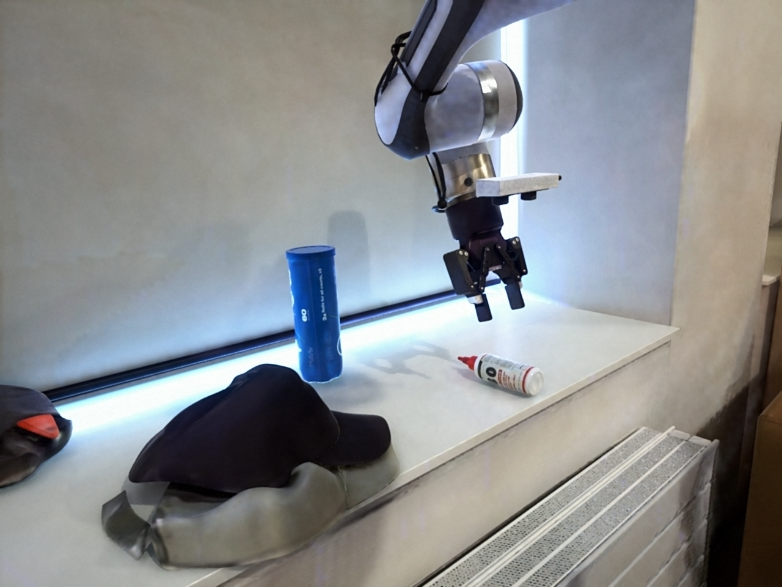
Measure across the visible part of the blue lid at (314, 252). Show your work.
Actual span ≈ 7.7 cm
Edges: (285, 254), (335, 251)
Apparent span = √((335 - 285)² + (254 - 251)²) = 50 px
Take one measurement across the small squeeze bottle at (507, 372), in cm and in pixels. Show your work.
Actual span ≈ 10.5 cm
Edges: (475, 362), (543, 384)
Apparent span = √((543 - 475)² + (384 - 362)²) = 71 px
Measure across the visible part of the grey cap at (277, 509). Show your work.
Actual span ≈ 25.3 cm
Edges: (114, 540), (379, 491)
Apparent span = √((379 - 114)² + (540 - 491)²) = 269 px
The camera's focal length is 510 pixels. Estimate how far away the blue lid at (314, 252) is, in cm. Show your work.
Distance = focal length × actual span / apparent span = 510 × 7.7 / 50 = 78.5 cm
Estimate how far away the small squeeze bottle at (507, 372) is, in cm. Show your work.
Distance = focal length × actual span / apparent span = 510 × 10.5 / 71 = 75.4 cm
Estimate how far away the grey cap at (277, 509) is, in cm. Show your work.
Distance = focal length × actual span / apparent span = 510 × 25.3 / 269 = 48.0 cm
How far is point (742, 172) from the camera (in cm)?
112.3
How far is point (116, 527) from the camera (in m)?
0.484
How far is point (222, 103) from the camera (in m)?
0.787
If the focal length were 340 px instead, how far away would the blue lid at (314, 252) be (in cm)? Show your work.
Distance = focal length × actual span / apparent span = 340 × 7.7 / 50 = 52.4 cm
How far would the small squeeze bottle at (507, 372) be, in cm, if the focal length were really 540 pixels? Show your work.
Distance = focal length × actual span / apparent span = 540 × 10.5 / 71 = 79.9 cm
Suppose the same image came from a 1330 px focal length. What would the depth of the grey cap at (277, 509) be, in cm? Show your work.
Distance = focal length × actual span / apparent span = 1330 × 25.3 / 269 = 125.1 cm
